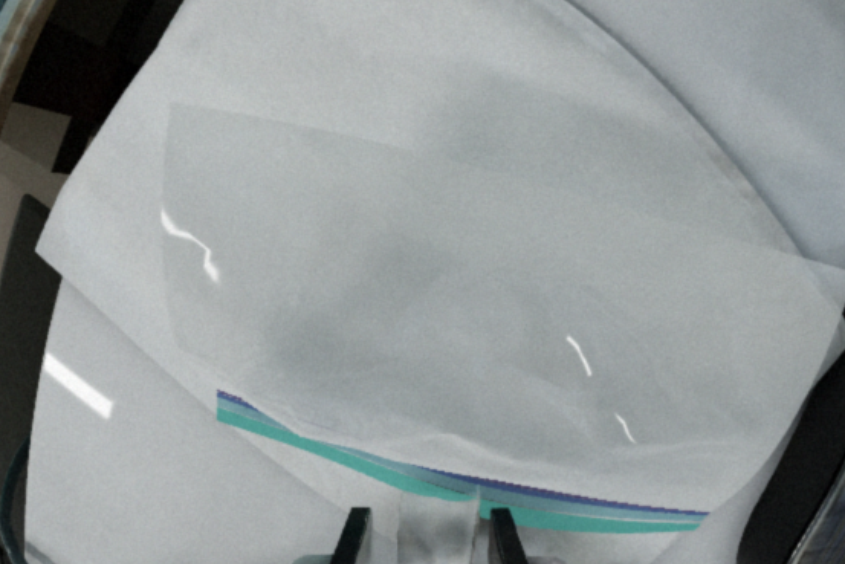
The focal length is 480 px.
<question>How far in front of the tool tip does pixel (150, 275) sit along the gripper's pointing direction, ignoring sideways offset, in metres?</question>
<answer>0.007 m</answer>
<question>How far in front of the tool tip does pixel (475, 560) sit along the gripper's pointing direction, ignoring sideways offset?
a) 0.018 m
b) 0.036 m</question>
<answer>a) 0.018 m</answer>
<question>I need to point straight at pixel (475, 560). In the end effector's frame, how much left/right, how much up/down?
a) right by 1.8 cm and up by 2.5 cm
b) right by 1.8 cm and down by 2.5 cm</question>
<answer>b) right by 1.8 cm and down by 2.5 cm</answer>
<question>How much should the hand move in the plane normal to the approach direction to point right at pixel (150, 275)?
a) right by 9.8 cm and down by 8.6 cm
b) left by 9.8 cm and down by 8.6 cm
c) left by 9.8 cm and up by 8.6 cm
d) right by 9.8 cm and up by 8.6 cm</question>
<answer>c) left by 9.8 cm and up by 8.6 cm</answer>
